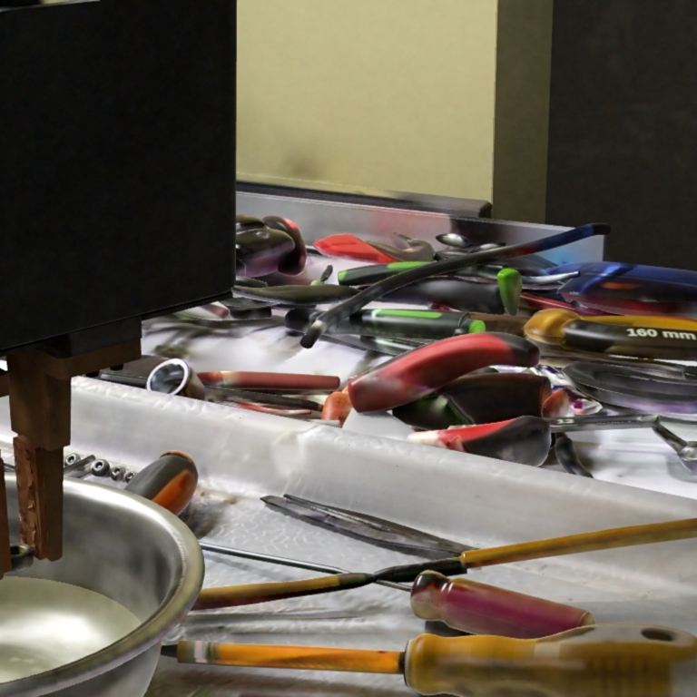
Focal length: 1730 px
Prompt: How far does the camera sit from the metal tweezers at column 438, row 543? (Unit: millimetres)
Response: approx. 590mm

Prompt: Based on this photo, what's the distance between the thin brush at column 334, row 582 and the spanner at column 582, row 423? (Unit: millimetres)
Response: approx. 156mm

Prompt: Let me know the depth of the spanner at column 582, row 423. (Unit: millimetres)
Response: approx. 667mm

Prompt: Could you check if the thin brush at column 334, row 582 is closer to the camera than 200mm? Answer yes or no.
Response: no

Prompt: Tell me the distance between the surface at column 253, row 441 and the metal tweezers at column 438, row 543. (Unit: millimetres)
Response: approx. 90mm

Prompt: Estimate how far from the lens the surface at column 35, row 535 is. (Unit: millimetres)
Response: approx. 493mm

